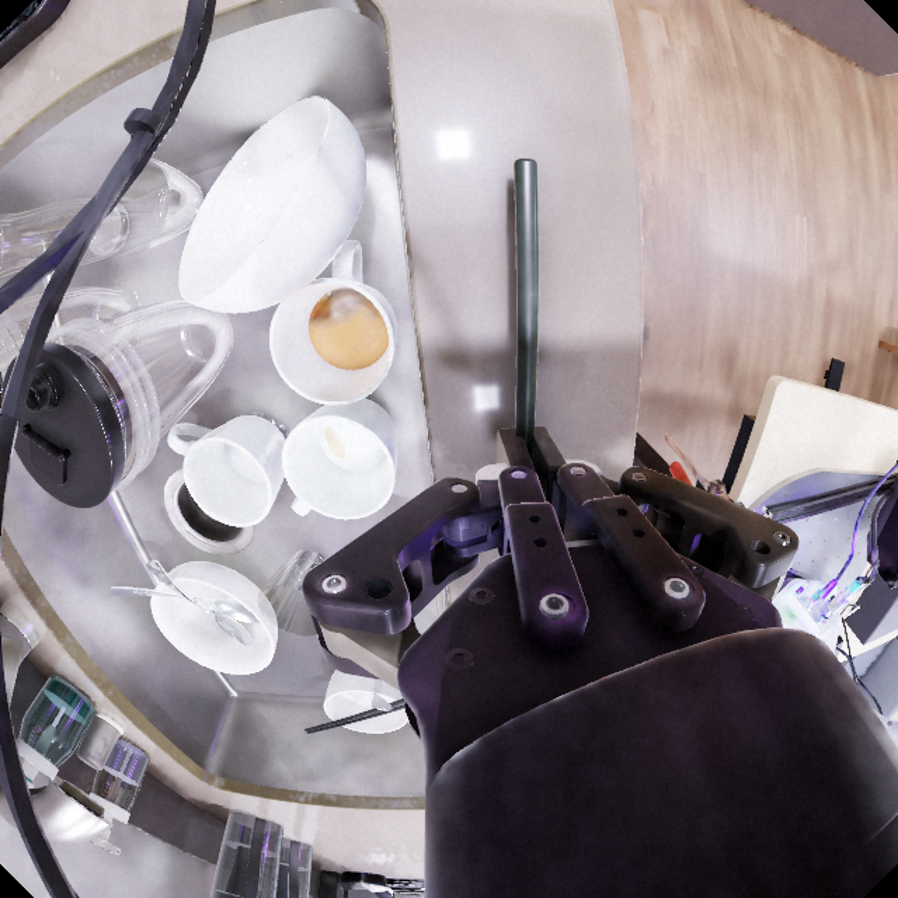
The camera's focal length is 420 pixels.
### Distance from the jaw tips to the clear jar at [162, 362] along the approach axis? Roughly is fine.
approximately 6 centimetres

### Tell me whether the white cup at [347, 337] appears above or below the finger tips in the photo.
above

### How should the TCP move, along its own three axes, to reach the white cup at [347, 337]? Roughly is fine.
left: 10 centimetres, then up: 2 centimetres, then forward: 18 centimetres

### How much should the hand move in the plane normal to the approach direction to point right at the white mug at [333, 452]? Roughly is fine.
left: 13 centimetres, then down: 9 centimetres

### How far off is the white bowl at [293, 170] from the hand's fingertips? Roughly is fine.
approximately 28 centimetres

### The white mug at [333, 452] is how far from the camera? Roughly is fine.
approximately 38 centimetres

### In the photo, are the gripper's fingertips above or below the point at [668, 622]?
above

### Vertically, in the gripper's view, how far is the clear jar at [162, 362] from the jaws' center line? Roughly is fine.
up: 3 centimetres

